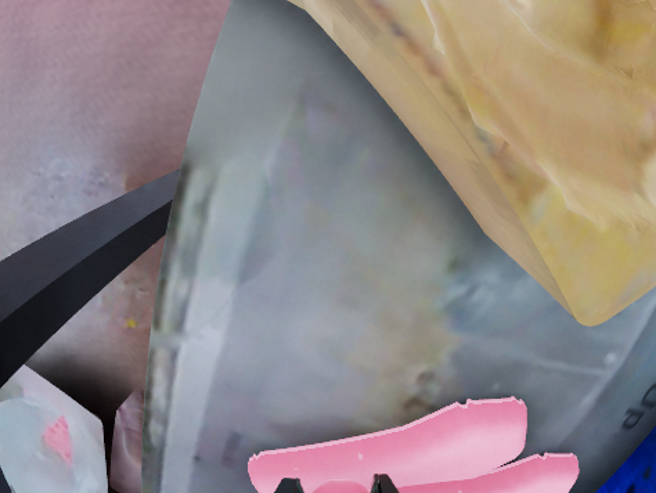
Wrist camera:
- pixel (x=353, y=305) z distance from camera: 84 mm.
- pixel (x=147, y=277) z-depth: 860 mm.
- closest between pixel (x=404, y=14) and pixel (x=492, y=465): Pixel (x=404, y=14).
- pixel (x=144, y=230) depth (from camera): 331 mm.
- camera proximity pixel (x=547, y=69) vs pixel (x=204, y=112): Pixel (x=547, y=69).
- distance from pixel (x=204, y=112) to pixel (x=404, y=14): 49 mm.
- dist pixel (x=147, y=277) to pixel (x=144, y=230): 598 mm.
